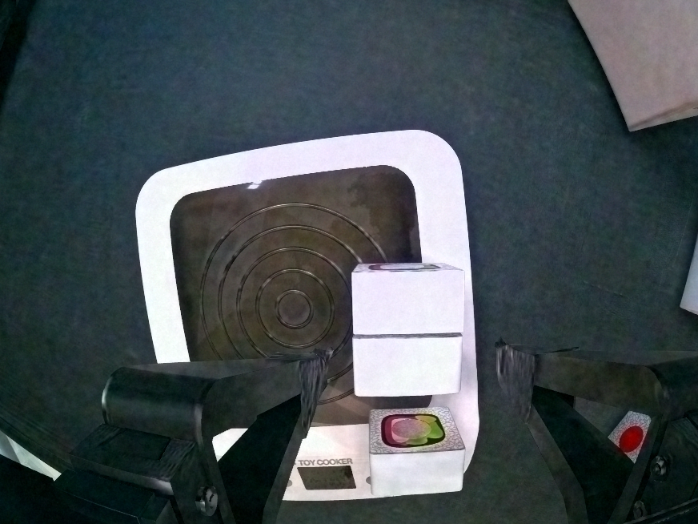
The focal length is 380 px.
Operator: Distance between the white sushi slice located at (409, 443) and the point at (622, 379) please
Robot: 9.3 centimetres
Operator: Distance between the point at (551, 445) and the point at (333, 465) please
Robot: 11.7 centimetres
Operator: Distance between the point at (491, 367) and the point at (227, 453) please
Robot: 15.1 centimetres
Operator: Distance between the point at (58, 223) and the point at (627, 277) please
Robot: 36.3 centimetres
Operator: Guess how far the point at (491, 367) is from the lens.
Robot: 19.0 centimetres
